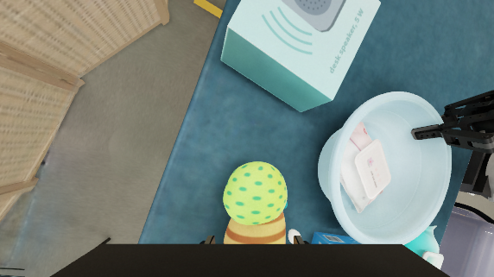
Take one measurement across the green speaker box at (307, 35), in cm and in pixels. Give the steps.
Actual size ≈ 16.4 cm
Endpoints: (240, 2), (353, 58)
Size in pixels = √((353 − 240)² + (58 − 2)²) = 126 px
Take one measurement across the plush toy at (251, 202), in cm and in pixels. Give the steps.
Actual size ≈ 9.5 cm
Endpoints: (223, 202), (287, 202)
Size in pixels = 287 − 223 = 64 px
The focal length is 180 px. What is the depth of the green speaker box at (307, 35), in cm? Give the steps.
Distance from the camera = focal length × actual size / size in pixels = 180 × 16.4 / 126 = 23.4 cm
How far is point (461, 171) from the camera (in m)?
0.476
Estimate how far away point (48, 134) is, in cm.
78.7
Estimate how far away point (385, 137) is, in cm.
37.3
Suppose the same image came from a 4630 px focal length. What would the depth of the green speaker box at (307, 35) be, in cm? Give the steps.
Distance from the camera = focal length × actual size / size in pixels = 4630 × 16.4 / 126 = 602.6 cm
